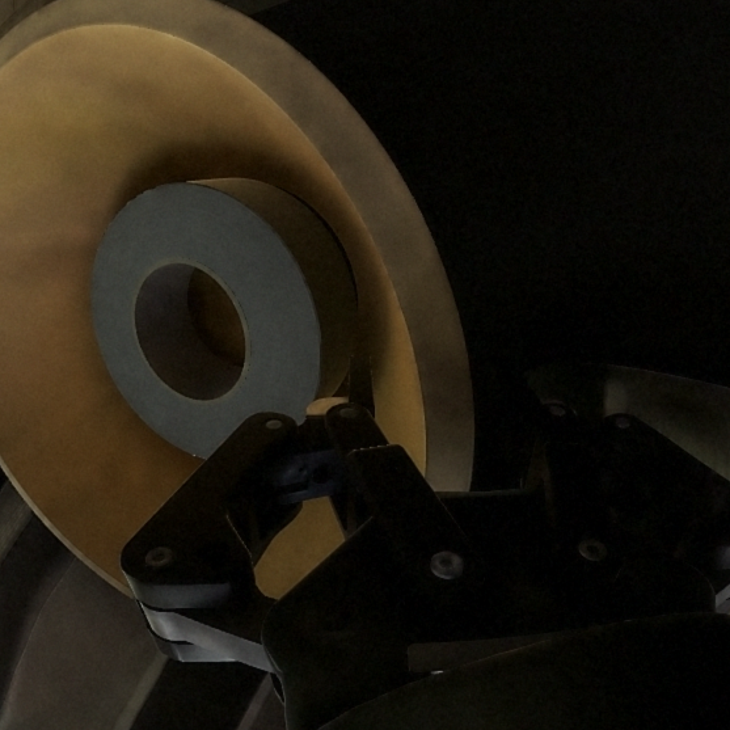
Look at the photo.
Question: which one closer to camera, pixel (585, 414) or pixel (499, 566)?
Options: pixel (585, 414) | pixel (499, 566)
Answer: pixel (499, 566)

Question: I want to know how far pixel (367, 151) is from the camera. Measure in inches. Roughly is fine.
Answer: 4 inches.

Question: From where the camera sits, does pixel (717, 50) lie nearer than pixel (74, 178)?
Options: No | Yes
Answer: Yes

